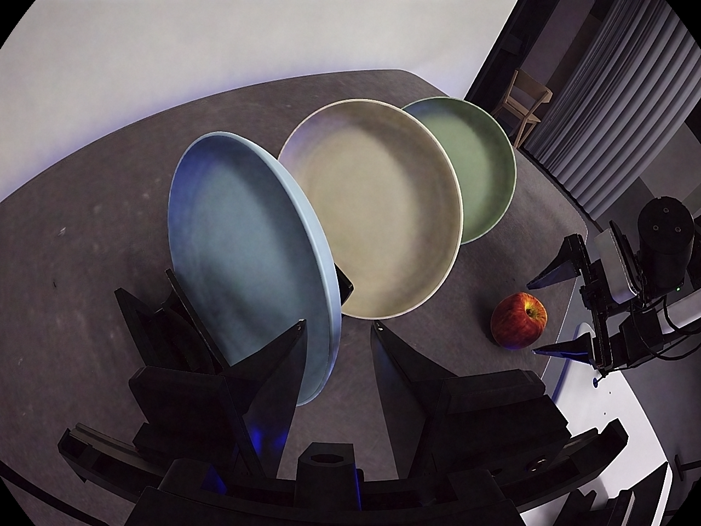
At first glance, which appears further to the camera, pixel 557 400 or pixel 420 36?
pixel 420 36

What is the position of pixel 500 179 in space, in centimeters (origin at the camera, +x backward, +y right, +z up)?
(-30.5, 18.4, 10.2)

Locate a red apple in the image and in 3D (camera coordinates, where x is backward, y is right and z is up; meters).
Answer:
(519,323), at (-0.280, 0.194, -0.070)

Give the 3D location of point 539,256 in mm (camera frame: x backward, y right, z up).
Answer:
(-449, 353, 13)

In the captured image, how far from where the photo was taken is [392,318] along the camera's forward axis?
0.31 metres

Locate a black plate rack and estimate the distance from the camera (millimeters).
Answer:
(161,333), 211 millimeters

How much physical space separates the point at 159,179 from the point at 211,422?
1.306ft

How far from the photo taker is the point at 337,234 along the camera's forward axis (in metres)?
0.28

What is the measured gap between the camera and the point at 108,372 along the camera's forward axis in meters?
0.20

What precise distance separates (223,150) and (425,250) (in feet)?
0.57

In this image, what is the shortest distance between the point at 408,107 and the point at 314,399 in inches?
14.10

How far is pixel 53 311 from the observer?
0.20 meters

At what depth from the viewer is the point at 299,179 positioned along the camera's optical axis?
286mm

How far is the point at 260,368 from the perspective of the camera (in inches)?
3.17

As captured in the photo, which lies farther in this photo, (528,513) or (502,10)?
(502,10)

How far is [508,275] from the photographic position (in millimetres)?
398

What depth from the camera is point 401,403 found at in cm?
7.9

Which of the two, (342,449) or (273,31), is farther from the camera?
(273,31)

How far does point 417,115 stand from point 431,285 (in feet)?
0.80
